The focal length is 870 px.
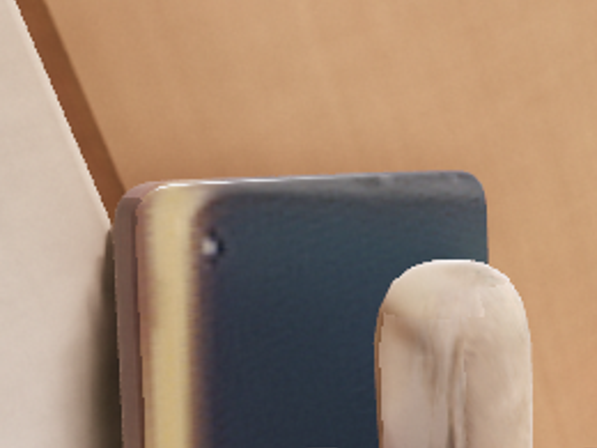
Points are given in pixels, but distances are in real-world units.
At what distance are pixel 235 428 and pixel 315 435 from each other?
0.017 metres

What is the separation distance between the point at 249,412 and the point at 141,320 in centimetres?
2.6

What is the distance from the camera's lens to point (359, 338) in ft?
0.559

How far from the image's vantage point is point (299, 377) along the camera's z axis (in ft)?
0.537

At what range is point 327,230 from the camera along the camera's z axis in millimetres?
166

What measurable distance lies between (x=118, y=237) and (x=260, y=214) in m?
0.024

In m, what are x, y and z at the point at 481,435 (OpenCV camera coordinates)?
(0.024, 0.028, 0.113)

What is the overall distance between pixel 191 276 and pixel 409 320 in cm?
4.9

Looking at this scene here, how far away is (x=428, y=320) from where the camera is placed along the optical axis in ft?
0.374

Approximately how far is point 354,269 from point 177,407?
41mm

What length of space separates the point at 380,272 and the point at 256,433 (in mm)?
38

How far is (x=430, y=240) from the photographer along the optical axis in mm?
179

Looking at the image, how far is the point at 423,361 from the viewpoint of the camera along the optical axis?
114 mm

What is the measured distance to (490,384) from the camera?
11.3 centimetres

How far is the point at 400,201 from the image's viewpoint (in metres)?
0.174

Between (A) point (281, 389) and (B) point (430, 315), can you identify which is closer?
(B) point (430, 315)

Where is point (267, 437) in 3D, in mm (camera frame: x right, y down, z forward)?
(-5, 38, 161)

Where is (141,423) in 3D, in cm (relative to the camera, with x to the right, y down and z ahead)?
(-2.5, 3.2, 14.9)

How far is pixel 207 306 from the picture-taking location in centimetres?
15.4
